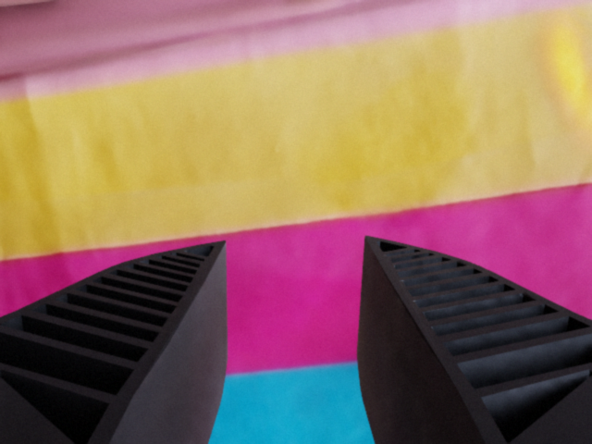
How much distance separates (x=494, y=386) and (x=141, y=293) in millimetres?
45

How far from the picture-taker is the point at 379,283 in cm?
8.0

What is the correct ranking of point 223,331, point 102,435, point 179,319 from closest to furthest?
point 102,435
point 179,319
point 223,331

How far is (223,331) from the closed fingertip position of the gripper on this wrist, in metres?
0.01

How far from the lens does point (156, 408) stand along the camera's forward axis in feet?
0.19

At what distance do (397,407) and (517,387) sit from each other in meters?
0.02

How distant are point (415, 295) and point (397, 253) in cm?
1.4

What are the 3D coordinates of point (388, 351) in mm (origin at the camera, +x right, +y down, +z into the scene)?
(13, 18, 75)

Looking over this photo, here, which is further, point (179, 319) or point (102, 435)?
point (179, 319)

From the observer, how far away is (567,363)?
0.06 m

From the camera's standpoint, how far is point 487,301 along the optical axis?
6.9 cm

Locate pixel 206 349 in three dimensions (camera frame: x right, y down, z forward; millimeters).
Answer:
(-13, 19, 80)

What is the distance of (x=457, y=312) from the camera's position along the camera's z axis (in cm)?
6.7

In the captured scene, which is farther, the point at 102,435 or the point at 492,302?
the point at 492,302

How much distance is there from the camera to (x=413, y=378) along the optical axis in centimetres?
6.3

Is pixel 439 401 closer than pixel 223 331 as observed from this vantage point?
Yes

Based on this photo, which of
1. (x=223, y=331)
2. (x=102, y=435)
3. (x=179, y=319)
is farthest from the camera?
(x=223, y=331)

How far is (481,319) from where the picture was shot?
0.210ft

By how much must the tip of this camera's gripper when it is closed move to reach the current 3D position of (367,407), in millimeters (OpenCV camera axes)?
(12, 14, -9)

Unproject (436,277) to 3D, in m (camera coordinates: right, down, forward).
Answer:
(0.020, 0.008, 0.077)

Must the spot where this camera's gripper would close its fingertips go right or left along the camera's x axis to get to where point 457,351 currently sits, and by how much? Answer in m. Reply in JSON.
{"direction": "right", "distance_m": 0.018}

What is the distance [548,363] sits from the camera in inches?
2.34

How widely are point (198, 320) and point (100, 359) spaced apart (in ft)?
0.06

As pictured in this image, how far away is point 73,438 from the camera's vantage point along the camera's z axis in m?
0.05

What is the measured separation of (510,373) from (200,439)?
0.146ft

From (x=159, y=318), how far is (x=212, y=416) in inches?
1.12
